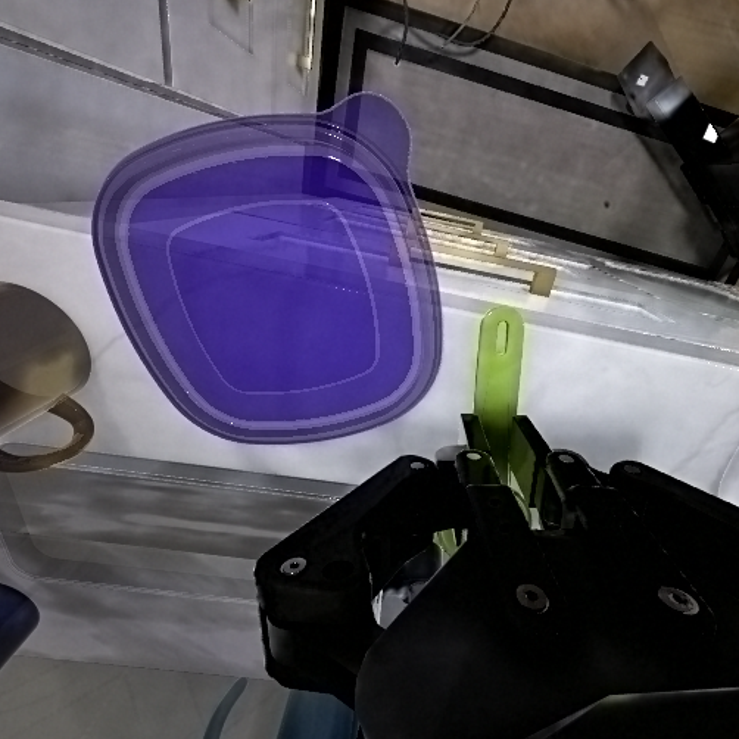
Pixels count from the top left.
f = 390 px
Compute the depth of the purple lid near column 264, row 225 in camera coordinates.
20.9 cm
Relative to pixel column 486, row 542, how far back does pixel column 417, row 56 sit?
81.8 cm
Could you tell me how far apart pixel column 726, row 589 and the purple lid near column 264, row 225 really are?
22.7 cm
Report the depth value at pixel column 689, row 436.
21.9 cm
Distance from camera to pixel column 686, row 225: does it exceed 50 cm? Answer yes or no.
yes
